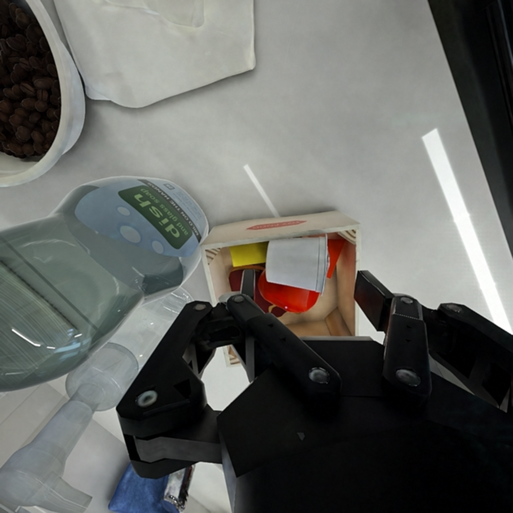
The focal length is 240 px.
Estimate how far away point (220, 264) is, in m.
0.248
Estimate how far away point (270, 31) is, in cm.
19.6
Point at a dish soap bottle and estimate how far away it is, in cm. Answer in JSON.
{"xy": [87, 244], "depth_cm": 10.0}
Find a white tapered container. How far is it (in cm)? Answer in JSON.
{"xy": [307, 266], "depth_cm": 17.6}
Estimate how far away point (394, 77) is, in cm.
20.5
